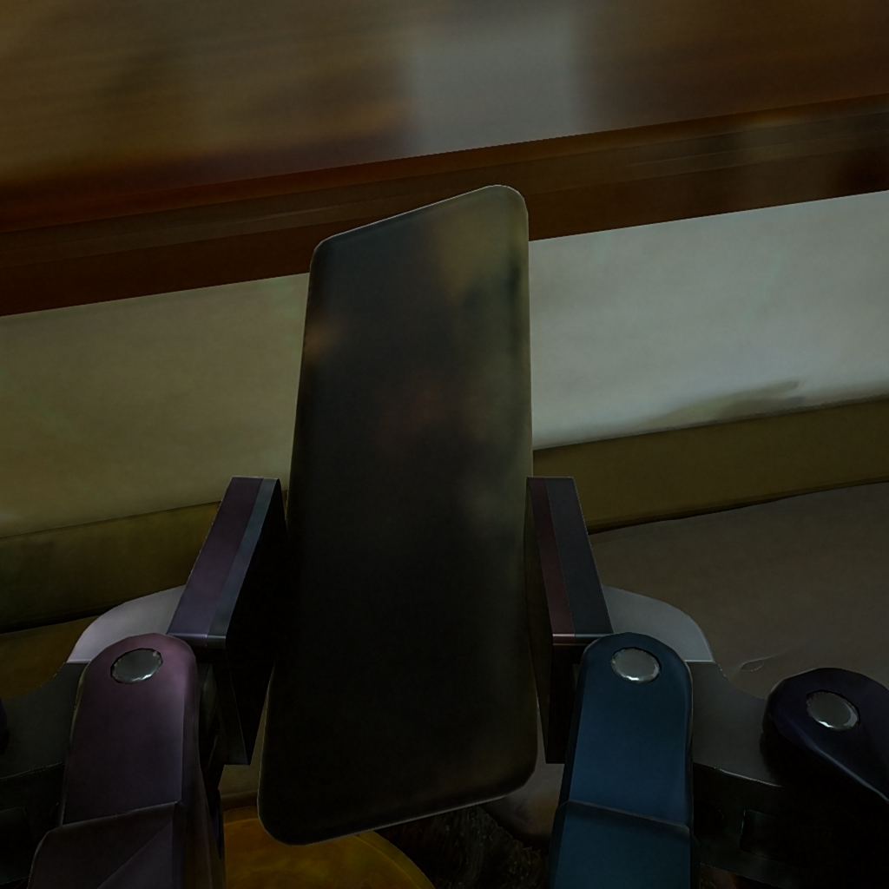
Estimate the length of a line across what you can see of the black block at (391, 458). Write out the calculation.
Actual size ≈ 10.5 cm
Endpoints: (387, 218), (398, 823)
Size in pixels = sqrt((398 - 387)^2 + (823 - 218)^2) = 605 px
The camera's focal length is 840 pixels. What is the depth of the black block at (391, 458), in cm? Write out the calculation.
Distance from the camera = focal length * actual size / size in pixels = 840 * 10.5 / 605 = 14.6 cm
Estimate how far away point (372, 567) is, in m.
0.133
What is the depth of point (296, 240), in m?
0.235
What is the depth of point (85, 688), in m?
0.087
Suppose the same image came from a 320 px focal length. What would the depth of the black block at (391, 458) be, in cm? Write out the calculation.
Distance from the camera = focal length * actual size / size in pixels = 320 * 10.5 / 605 = 5.6 cm
